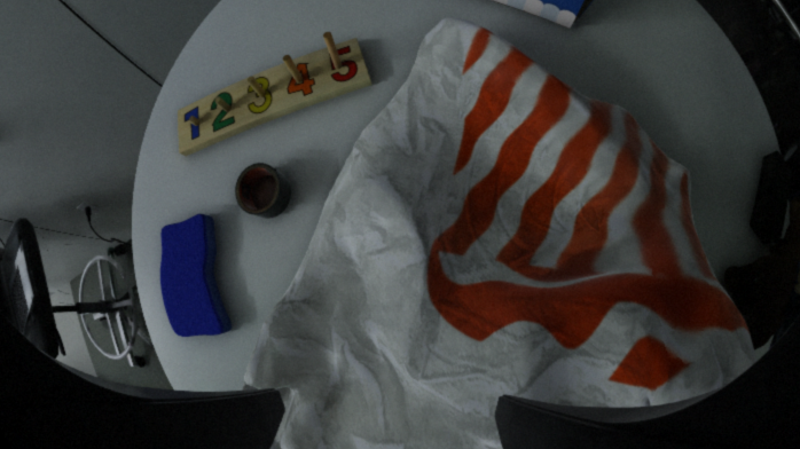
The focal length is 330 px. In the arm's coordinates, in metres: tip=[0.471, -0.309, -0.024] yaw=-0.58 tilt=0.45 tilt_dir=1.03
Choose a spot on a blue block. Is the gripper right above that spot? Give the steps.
Blue block: pixel (195, 293)
Where the gripper would land: (399, 351)
Gap right in the image ≈ -0.195 m
Gap up in the image ≈ 0.010 m
Image right, in the arm's axes = (cos(yaw), sin(yaw)) = (cos(-0.58), sin(-0.58)) = (0.836, -0.548)
Image up, in the arm's axes = (-sin(yaw), cos(yaw)) = (0.548, 0.836)
Move = gap right × image right + gap up × image up = -0.195 × (0.836, -0.548) + 0.010 × (0.548, 0.836) = (-0.158, 0.115) m
Target = tip + move = (0.471, -0.309) + (-0.158, 0.115) = (0.313, -0.194) m
Distance to move = √((-0.158)² + 0.115²) = 0.195 m
Lined up (within 0.02 m)? 0.195 ≥ 0.02, so no
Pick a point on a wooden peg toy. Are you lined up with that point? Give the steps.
Wooden peg toy: pixel (279, 94)
Where the gripper would land: (399, 351)
Gap right in the image ≈ -0.125 m
Gap up in the image ≈ 0.205 m
Image right, in the arm's axes = (cos(yaw), sin(yaw)) = (cos(-0.58), sin(-0.58)) = (0.836, -0.548)
Image up, in the arm's axes = (-sin(yaw), cos(yaw)) = (0.548, 0.836)
Move = gap right × image right + gap up × image up = -0.125 × (0.836, -0.548) + 0.205 × (0.548, 0.836) = (0.008, 0.240) m
Target = tip + move = (0.471, -0.309) + (0.008, 0.240) = (0.479, -0.069) m
Distance to move = √(0.008² + 0.240²) = 0.240 m
Lined up (within 0.02 m)? 0.240 ≥ 0.02, so no
